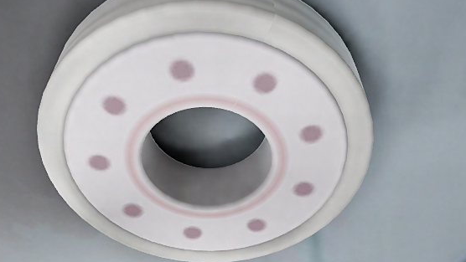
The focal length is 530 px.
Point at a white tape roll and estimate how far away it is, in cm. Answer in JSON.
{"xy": [134, 40], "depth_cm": 7.0}
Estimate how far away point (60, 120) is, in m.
0.079
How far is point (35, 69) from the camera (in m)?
0.086
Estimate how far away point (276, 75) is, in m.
0.074
